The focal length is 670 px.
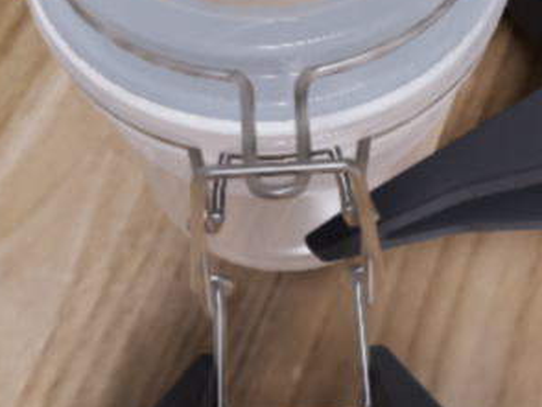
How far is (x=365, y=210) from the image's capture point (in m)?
0.09

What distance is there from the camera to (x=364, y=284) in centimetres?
10.3

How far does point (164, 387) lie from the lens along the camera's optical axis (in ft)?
0.52

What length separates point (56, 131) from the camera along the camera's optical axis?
0.18 m

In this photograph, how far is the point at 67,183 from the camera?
0.18 meters

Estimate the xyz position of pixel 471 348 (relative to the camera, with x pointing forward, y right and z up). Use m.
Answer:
(0.156, 0.047, -0.034)

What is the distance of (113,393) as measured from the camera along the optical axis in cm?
15.8

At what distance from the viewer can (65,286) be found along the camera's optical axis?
0.17m

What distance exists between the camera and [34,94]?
0.622 feet

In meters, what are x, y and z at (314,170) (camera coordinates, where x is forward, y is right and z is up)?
(0.082, 0.005, 0.004)

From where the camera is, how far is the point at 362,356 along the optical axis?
102 mm
